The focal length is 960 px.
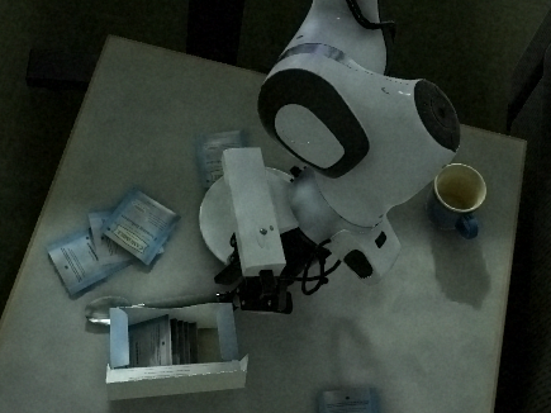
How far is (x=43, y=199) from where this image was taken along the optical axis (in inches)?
64.37

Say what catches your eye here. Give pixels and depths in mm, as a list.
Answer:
- tea sachet (143, 238): 1116 mm
- cup (456, 194): 1181 mm

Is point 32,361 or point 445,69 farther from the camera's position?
point 445,69

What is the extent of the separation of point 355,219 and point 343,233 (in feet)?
0.065

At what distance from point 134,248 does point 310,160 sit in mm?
321

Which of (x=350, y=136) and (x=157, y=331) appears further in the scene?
(x=157, y=331)

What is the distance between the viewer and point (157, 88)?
3.990 feet

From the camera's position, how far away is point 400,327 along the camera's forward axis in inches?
43.80

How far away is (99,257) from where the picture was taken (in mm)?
1101

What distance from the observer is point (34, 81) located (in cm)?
165.2

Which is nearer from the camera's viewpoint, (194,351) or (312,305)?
(194,351)

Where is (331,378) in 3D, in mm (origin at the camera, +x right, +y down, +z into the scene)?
(62, 192, 1077)

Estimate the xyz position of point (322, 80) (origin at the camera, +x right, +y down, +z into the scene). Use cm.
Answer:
(4.1, -11.0, 83.9)

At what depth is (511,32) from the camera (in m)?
1.906

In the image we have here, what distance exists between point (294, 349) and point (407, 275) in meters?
0.166

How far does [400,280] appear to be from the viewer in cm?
113.8

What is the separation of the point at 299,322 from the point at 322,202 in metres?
0.235

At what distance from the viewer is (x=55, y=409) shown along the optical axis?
1027 millimetres
